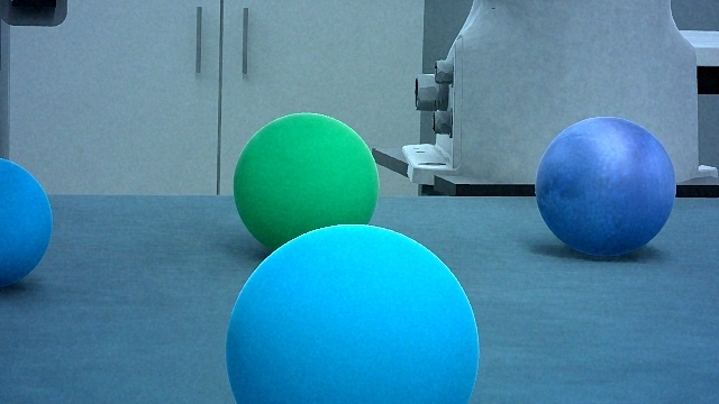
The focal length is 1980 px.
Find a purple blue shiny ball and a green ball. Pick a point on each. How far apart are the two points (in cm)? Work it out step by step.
Purple blue shiny ball: pixel (628, 174), depth ≈ 85.9 cm
Green ball: pixel (273, 184), depth ≈ 83.0 cm
Difference across the image ≈ 15.2 cm
Depth difference = 85.9 - 83.0 = 2.9 cm
Total distance = √(difference across the image² + depth difference²) = √(15.2² + 2.9²) = 15.5 cm
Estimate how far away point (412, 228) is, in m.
0.958
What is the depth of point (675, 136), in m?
1.143
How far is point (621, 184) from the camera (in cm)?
85.8
